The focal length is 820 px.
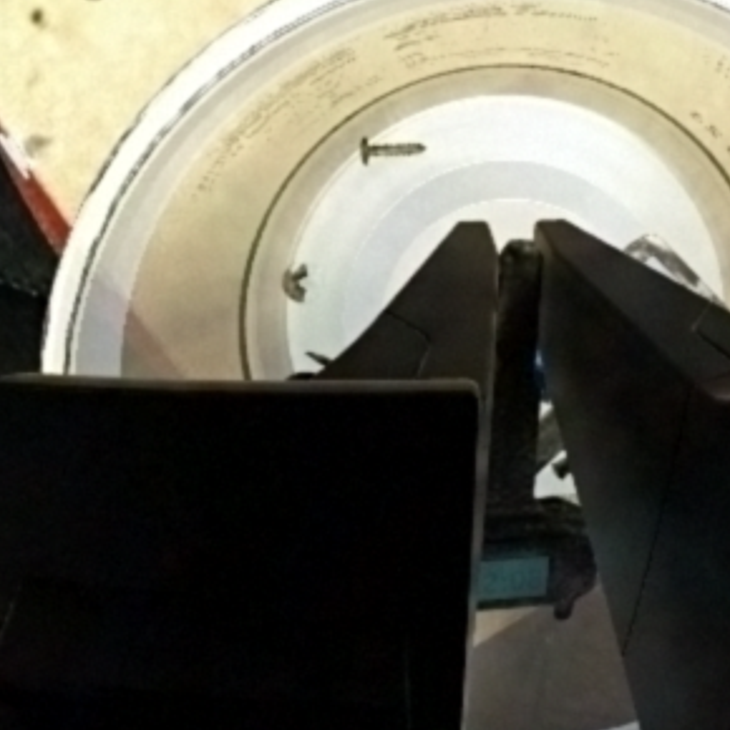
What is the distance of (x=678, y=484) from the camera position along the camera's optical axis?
0.212ft

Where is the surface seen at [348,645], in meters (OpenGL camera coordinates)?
(-0.001, -0.015, -0.043)

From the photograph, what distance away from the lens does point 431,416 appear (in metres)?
0.038

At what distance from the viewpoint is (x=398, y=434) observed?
0.038 meters

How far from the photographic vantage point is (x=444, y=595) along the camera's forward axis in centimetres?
4.6

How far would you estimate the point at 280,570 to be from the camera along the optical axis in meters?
0.045

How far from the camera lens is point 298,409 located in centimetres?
3.8

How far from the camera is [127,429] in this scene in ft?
0.129

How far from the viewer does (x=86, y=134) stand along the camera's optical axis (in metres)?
0.155

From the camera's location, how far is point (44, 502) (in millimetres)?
43
